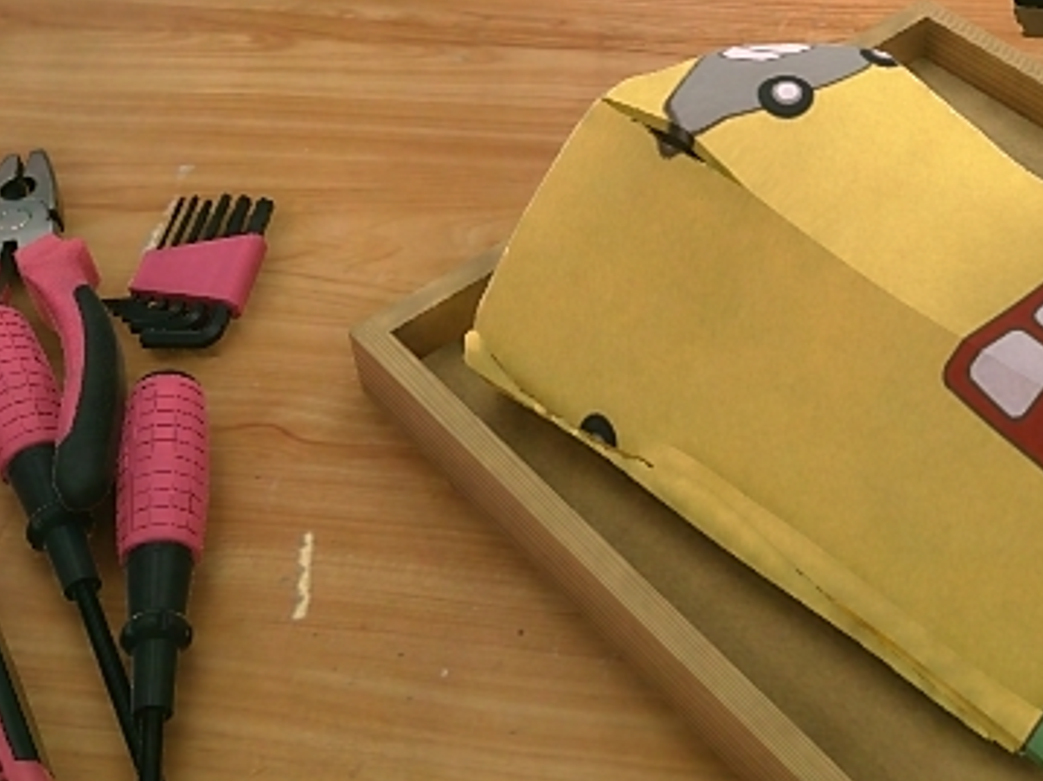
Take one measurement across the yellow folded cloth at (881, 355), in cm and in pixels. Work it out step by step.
Real span ≈ 12.3 cm
Endpoints: (738, 556), (1019, 163)
Span in the image = √((1019 - 738)² + (556 - 163)²) = 483 px
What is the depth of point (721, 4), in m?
0.576
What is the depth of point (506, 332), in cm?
40.7
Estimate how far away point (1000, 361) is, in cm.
35.2
